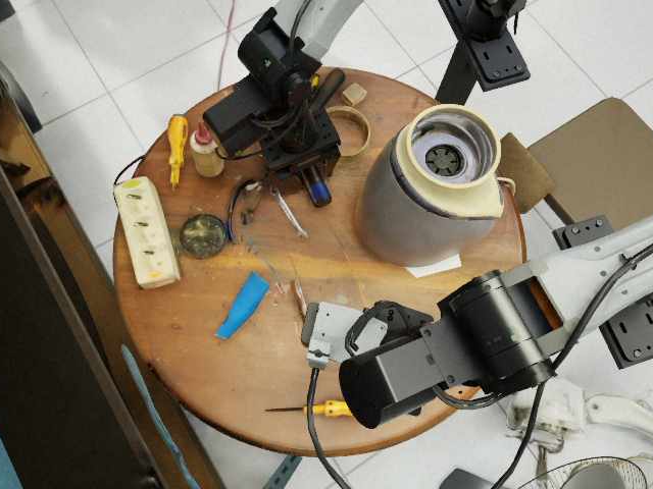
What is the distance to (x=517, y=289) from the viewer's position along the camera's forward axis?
43.3 centimetres

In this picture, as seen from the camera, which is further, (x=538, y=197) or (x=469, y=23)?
(x=538, y=197)

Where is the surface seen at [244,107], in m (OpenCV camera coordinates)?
(-0.095, -0.159, 0.682)

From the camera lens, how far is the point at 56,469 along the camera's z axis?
0.70m

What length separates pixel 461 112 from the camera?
28.34 inches

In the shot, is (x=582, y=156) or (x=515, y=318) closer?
(x=515, y=318)

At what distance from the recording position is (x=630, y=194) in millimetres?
1155

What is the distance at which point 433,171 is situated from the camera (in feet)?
2.37

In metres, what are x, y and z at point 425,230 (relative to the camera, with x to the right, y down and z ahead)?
(0.123, -0.017, 0.741)

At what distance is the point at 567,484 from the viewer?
1.00 meters

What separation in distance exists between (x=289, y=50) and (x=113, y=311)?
74.7cm

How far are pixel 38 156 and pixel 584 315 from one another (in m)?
1.20

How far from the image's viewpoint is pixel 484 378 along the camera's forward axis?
18.18 inches

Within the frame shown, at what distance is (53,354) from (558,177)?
937 millimetres

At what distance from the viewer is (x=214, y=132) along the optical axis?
26.81 inches

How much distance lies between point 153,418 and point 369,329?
1.125ft

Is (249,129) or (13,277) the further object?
(13,277)
